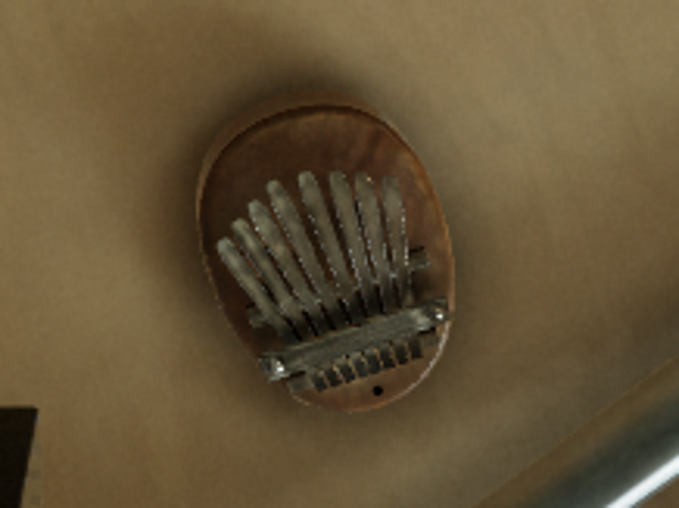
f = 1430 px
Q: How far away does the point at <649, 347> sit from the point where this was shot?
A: 33.7 cm
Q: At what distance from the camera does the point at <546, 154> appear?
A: 31.9 cm
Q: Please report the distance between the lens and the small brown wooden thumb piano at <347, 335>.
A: 30.4 cm
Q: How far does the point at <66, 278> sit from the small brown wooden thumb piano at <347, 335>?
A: 6.4 cm
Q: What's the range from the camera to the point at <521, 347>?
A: 33.3 cm
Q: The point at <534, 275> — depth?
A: 32.8 cm
